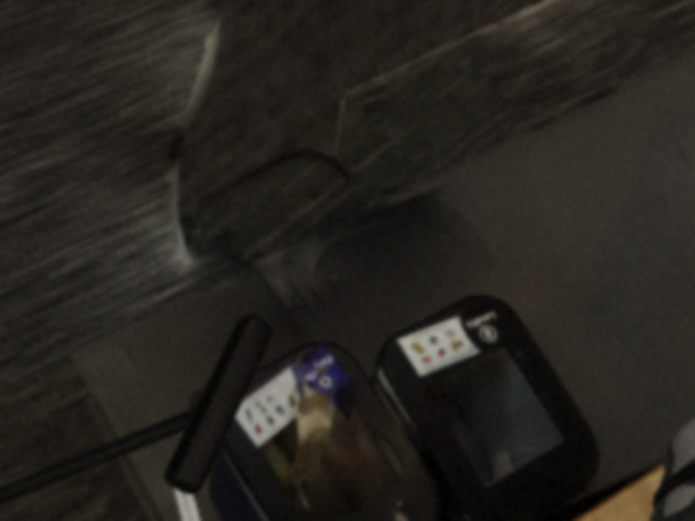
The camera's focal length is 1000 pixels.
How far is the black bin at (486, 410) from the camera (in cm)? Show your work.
Physical size: about 39.2 cm
Endpoints: (428, 314), (549, 512)
Apparent size = sqrt((549 - 428)^2 + (512 - 314)^2) = 232 px
Depth = focal length * physical size / apparent size = 1000 * 39.2 / 232 = 169.0 cm
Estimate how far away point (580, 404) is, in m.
2.309
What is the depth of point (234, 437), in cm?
165.1
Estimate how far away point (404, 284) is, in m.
2.366
